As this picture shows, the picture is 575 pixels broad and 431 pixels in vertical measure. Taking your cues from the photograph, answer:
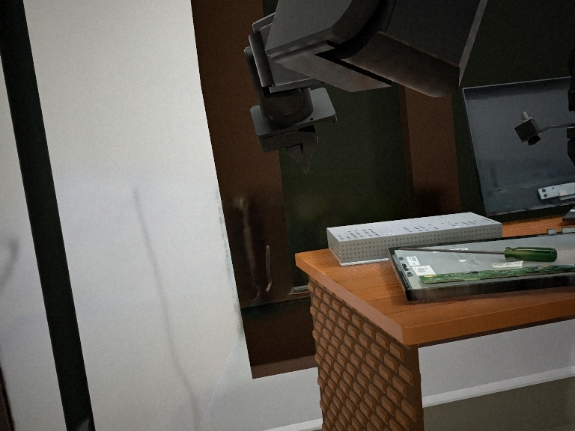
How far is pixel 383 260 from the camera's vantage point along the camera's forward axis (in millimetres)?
968

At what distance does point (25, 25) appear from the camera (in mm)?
565

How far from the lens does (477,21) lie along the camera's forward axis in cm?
46.7

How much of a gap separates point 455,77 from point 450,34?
0.116 feet

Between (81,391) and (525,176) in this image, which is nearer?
(81,391)

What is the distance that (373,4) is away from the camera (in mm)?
435

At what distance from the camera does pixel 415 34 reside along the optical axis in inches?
17.24

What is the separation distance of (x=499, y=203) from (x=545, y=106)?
20.8cm

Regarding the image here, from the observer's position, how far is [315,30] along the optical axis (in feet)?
1.570

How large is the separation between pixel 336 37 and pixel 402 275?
1.459ft

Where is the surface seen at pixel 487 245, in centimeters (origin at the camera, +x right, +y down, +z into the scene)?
(28.0, 4.3, 92.3)

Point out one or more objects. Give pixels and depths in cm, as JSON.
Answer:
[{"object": "long green handled screwdriver", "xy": [522, 256], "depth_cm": 81.1}, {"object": "silver perforated metal shield", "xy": [405, 233], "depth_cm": 97.5}]

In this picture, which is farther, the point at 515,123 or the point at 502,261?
the point at 515,123

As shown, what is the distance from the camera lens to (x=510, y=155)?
1184 millimetres

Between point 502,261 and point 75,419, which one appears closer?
point 75,419

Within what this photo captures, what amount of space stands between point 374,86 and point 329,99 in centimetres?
27.7

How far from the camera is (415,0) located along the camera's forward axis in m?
0.433

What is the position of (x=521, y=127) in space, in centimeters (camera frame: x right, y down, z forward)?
(32.6, -12.2, 91.4)
